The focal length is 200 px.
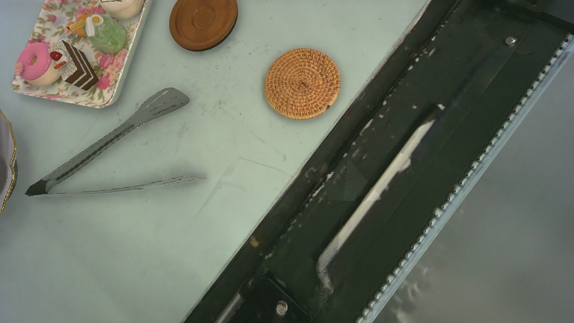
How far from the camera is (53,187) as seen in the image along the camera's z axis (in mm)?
308

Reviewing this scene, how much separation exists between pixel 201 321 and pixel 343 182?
0.26 meters

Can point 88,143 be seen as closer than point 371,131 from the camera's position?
No

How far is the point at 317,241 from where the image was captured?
9.10 inches

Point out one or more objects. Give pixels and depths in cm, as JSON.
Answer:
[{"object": "light brown woven coaster", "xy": [318, 81], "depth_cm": 25.6}, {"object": "green sweet", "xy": [107, 39], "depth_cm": 30.7}]

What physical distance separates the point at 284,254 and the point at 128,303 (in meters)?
0.22

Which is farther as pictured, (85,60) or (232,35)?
(85,60)

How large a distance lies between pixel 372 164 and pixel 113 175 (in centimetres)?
36.5

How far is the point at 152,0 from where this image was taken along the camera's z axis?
0.33m

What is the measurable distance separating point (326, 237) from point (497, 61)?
0.28m

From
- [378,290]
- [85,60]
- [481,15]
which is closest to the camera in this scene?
[378,290]

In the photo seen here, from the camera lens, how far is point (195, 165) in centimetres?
27.5

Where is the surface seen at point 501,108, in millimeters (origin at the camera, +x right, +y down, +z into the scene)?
(239, -59, 220)

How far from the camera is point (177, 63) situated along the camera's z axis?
306mm

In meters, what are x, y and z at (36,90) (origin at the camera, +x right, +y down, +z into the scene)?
(-0.432, -0.123, 0.341)

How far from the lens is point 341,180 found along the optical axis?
0.778ft

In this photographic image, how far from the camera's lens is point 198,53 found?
0.30 meters

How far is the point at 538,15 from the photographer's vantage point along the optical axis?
8.79 inches
